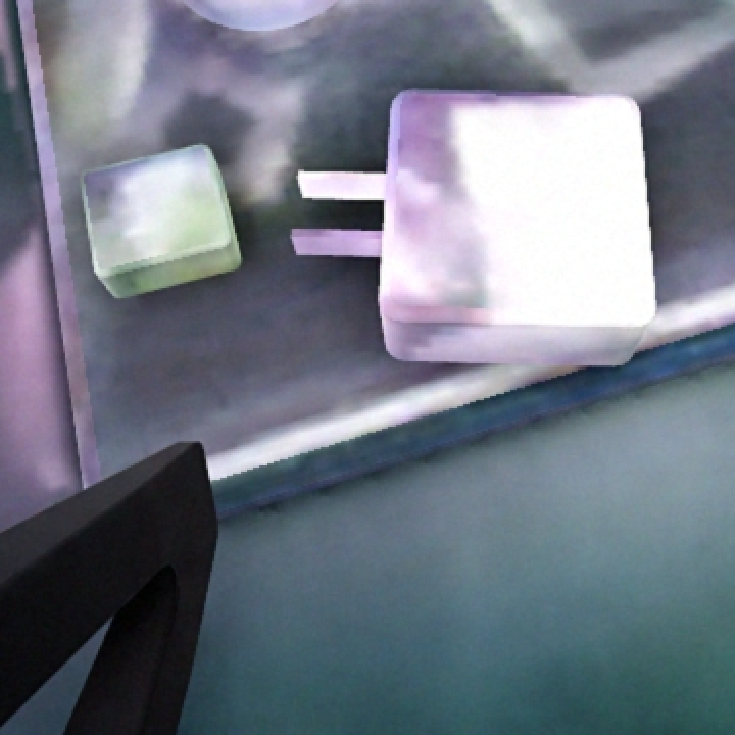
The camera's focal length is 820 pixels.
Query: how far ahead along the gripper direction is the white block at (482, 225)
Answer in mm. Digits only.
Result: 53
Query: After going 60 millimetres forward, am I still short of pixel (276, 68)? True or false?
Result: true
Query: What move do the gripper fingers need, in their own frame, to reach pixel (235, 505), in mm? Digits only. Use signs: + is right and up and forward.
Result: -44, -30, 31
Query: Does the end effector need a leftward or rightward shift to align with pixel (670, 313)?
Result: right
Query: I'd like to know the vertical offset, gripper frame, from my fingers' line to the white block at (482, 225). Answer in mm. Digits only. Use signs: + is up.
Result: 13
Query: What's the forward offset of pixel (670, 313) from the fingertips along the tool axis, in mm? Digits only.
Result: 58
